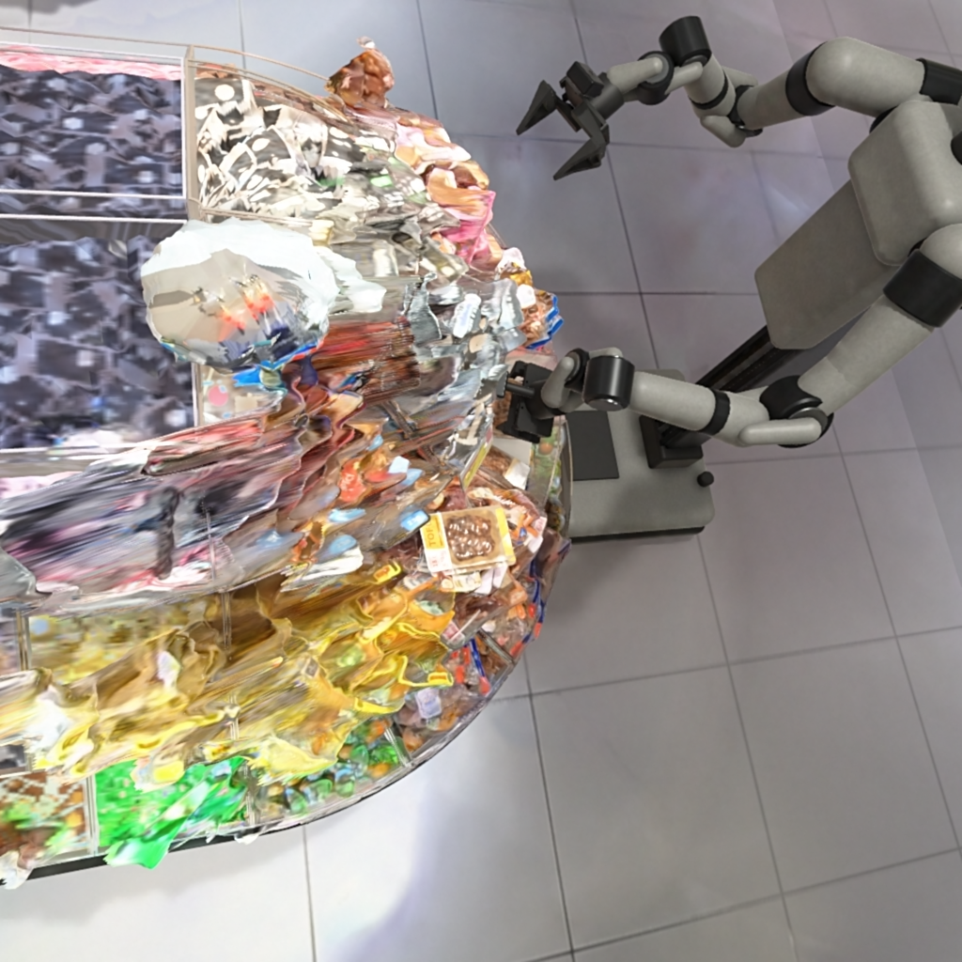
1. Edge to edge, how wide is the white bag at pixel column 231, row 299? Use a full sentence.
The white bag at pixel column 231, row 299 measures 17.0 cm across.
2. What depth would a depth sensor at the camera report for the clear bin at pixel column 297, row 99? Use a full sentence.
The clear bin at pixel column 297, row 99 has a depth from the camera of 86.7 cm.
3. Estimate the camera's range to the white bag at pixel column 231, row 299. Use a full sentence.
Seen from the camera, the white bag at pixel column 231, row 299 lies at a depth of 66.4 cm.
